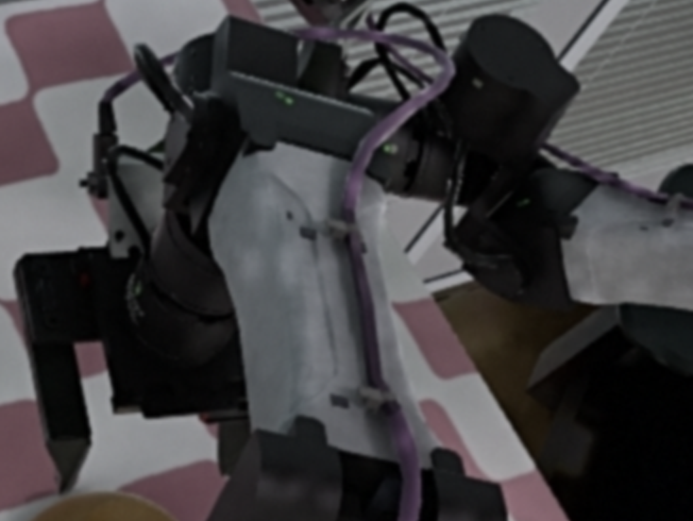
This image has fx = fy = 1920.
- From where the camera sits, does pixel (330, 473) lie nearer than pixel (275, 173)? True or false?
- True.
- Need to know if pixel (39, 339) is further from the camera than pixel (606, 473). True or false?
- False.
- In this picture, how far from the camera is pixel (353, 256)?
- 73 centimeters.
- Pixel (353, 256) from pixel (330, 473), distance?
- 12 centimeters.
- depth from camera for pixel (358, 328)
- 70 centimeters.
